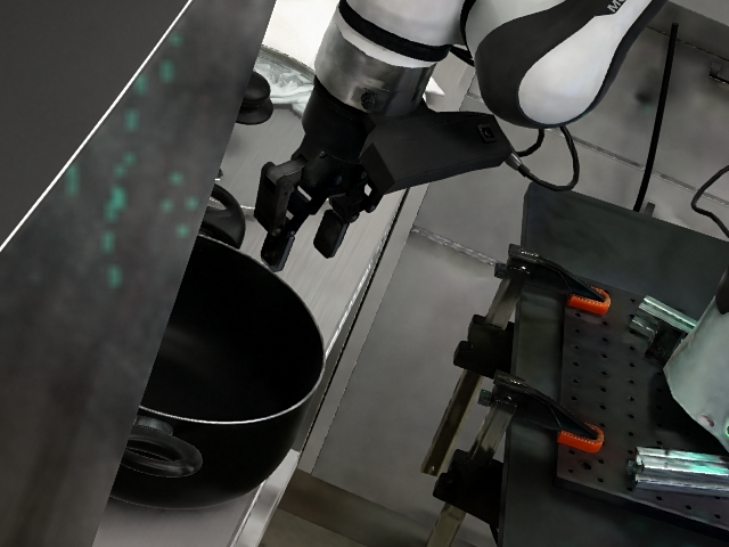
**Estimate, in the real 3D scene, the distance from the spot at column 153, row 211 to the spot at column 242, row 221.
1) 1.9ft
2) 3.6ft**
2)

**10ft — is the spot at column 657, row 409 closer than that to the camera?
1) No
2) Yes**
2)

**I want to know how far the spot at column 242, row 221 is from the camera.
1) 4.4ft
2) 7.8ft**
2)

